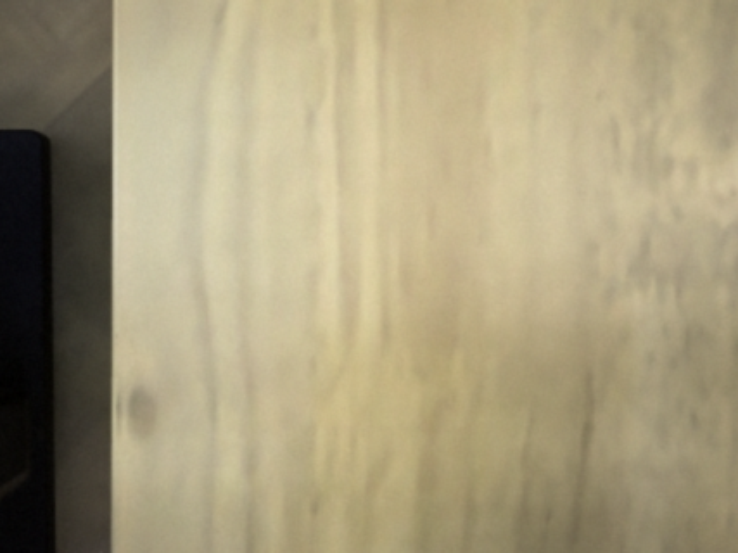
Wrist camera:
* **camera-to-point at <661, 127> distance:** 0.144 metres
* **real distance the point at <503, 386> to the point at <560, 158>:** 0.042 metres
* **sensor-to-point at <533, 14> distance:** 0.143 metres
